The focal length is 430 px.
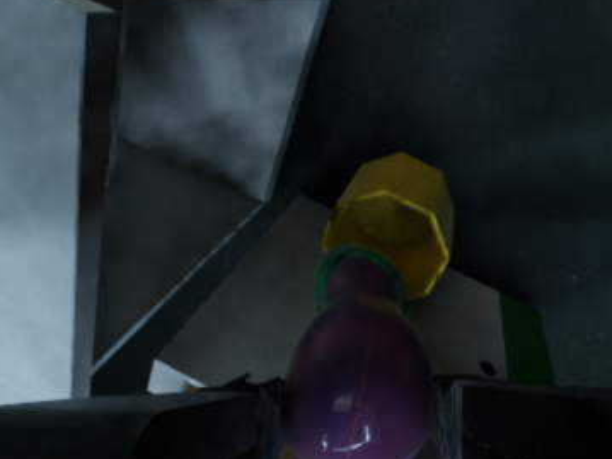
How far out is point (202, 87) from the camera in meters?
0.226

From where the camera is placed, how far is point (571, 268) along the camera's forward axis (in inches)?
8.62

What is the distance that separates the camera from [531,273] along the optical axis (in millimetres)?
228

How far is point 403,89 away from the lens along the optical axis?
8.13 inches

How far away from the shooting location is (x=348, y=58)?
0.209m

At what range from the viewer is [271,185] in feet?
0.813

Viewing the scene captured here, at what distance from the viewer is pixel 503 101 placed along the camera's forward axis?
0.193m

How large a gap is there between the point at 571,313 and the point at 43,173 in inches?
9.97

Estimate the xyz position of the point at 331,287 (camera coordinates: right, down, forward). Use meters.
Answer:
(0.009, 0.017, 0.132)

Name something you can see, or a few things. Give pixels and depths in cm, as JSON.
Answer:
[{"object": "purple eggplant toy", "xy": [370, 401], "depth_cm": 9.2}]

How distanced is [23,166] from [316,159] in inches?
7.08

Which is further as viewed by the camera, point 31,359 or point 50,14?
point 31,359

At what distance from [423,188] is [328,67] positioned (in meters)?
0.084

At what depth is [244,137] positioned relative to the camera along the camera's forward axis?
231mm

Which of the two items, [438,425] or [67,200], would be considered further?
[438,425]

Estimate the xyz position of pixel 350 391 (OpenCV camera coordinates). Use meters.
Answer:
(0.010, 0.034, 0.093)

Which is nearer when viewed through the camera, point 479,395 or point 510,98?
point 479,395

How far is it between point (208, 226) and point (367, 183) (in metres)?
0.082
